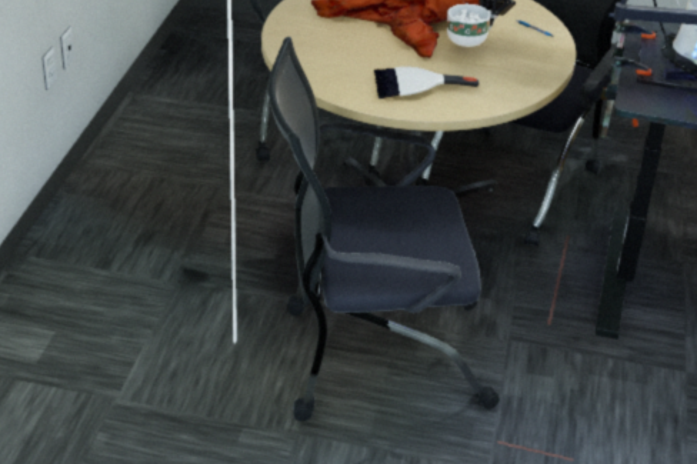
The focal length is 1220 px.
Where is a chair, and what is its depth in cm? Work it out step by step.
Pixel: (360, 247)
Opposite edges: (294, 230), (462, 217)
Size in pixels = √((462 − 294)² + (230 − 217)²) = 169 px
Real size ≈ 45.8 cm
Depth = focal length × real size / size in pixels = 1220 × 45.8 / 169 = 330.6 cm
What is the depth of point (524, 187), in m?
4.144
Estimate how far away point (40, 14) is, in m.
3.720
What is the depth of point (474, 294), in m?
3.030
